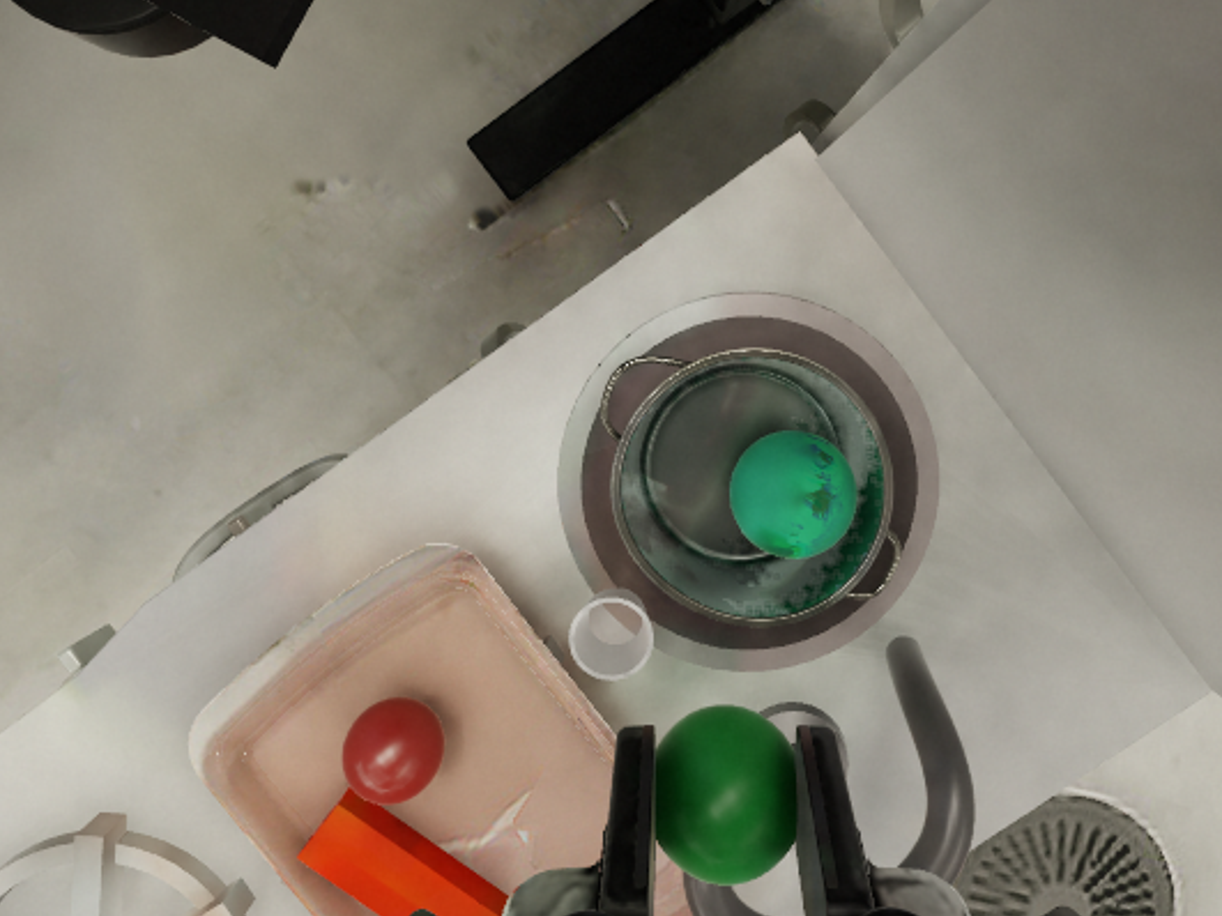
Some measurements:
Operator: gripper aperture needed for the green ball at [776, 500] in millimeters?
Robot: 55 millimetres
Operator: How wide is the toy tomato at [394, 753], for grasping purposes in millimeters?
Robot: 38 millimetres
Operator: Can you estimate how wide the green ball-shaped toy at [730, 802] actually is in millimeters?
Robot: 23 millimetres
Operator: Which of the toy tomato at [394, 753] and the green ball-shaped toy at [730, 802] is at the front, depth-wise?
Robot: the green ball-shaped toy
